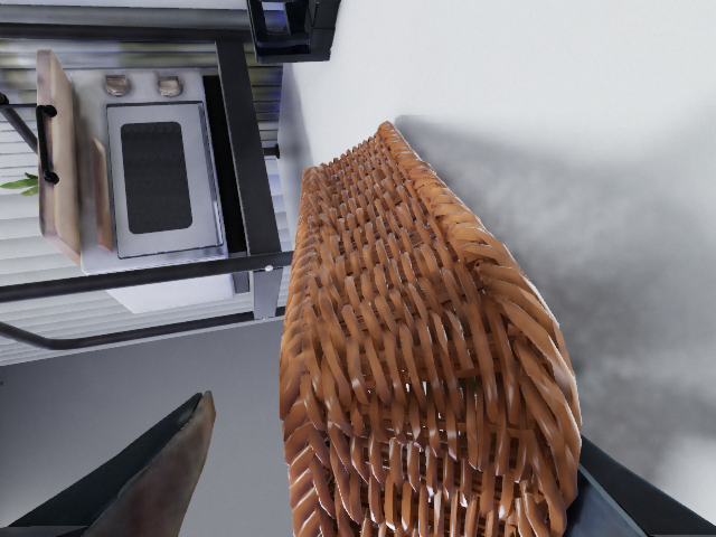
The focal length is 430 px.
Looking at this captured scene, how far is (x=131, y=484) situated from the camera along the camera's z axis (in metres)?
0.090

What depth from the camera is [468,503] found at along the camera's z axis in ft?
0.365

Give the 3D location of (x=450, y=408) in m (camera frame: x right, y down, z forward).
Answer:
(0.022, 0.034, 0.103)

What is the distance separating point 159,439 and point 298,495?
4.6 centimetres

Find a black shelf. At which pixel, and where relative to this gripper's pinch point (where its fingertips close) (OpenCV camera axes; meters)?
(235, 94), offset (-0.178, -0.294, 0.489)

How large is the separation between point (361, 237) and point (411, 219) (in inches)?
0.85

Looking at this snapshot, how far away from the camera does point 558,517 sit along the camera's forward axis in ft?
0.300

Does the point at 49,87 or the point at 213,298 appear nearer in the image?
the point at 49,87

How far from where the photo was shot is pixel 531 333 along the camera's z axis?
0.299 ft

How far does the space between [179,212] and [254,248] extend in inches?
5.52

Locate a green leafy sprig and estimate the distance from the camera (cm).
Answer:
[30, 191], 58.9 cm

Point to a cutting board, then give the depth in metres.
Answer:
(62, 179), 0.546 metres

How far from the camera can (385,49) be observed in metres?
0.317

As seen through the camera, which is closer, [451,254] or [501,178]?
[451,254]

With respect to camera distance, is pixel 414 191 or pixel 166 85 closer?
pixel 414 191

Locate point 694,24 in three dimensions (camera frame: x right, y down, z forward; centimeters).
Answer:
(9.0, -6.5, 11.5)

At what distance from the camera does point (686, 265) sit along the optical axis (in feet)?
0.413

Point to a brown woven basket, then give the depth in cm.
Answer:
(345, 452), 11.8 cm

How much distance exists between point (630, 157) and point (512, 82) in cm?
7.0

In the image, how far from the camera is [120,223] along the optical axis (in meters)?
0.587

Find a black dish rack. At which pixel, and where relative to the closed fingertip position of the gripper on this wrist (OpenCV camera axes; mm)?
(301, 20), offset (-61, -306, 326)

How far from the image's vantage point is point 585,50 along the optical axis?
150 millimetres
